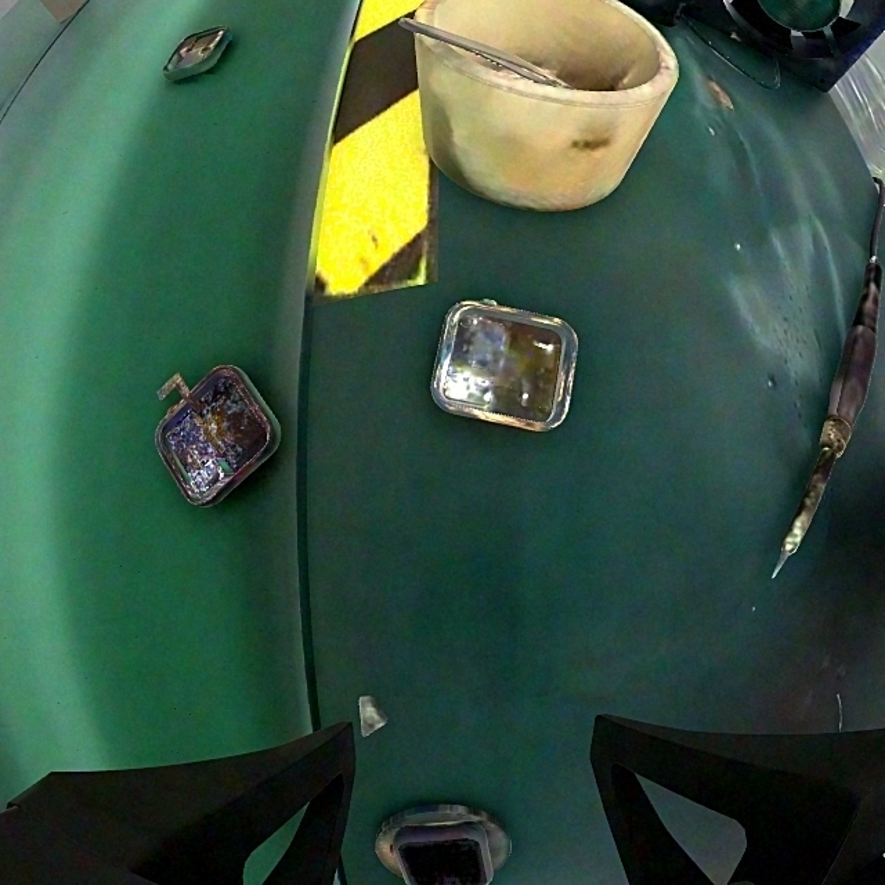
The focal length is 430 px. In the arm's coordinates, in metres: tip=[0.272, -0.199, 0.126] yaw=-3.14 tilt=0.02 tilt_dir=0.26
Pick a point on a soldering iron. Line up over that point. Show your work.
Soldering iron: at (844, 414)
Where the gripper would land: (468, 667)
Gap right in the image: about 0.153 m
Gap up in the image: about 0.088 m
Image right, in the arm's axes = (cos(yaw), sin(yaw)) = (cos(-3.14), sin(-3.14)) = (-1.000, -0.002)
Image up, in the arm's axes = (-sin(yaw), cos(yaw)) = (0.002, -1.000)
Move = gap right * image right + gap up * image up = 0.153 * (-1.000, -0.002) + 0.088 * (0.002, -1.000) = (-0.153, -0.088) m
Goal = tip + move = (0.272, -0.199) + (-0.153, -0.088) = (0.119, -0.287) m
Distance to move = sqrt((-0.153)^2 + (-0.088)^2) = 0.177 m
Already lined up (within 0.02 m)? 0.177 >= 0.02, so no
